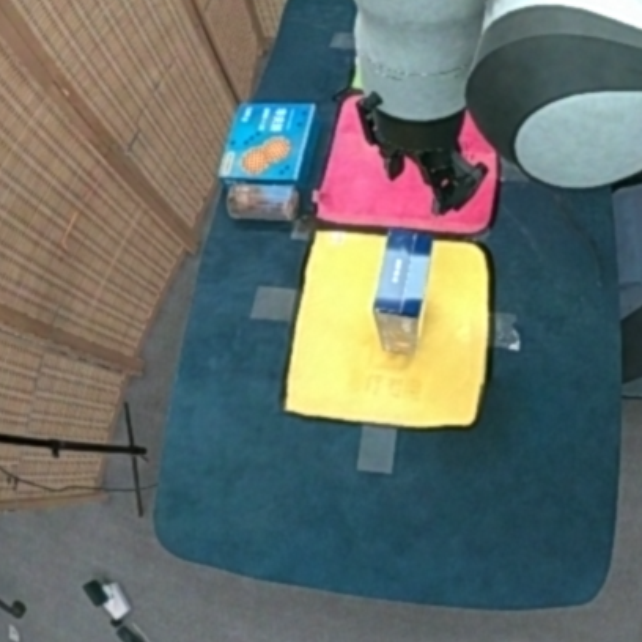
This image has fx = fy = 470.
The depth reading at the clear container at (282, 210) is 74.9 cm.
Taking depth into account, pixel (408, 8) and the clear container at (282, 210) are 55.2 cm apart.
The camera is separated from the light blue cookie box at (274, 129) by 79.4 cm.
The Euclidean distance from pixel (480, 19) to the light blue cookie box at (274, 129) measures 61.9 cm.
